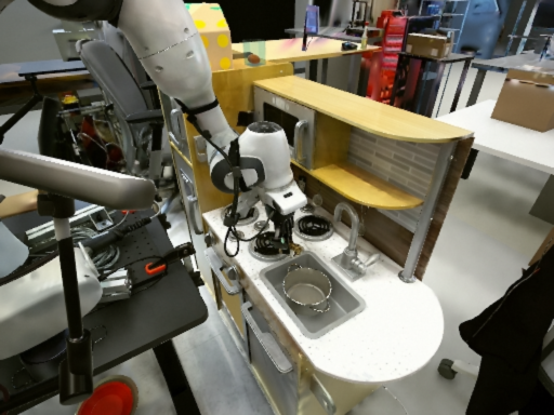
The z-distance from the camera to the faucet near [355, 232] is 797 mm.
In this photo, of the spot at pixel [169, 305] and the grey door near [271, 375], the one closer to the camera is the spot at pixel [169, 305].
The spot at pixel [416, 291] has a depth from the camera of 814 mm.
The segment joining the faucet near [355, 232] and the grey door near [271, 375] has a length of 565 mm.
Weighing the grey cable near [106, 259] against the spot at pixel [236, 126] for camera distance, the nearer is the grey cable near [106, 259].
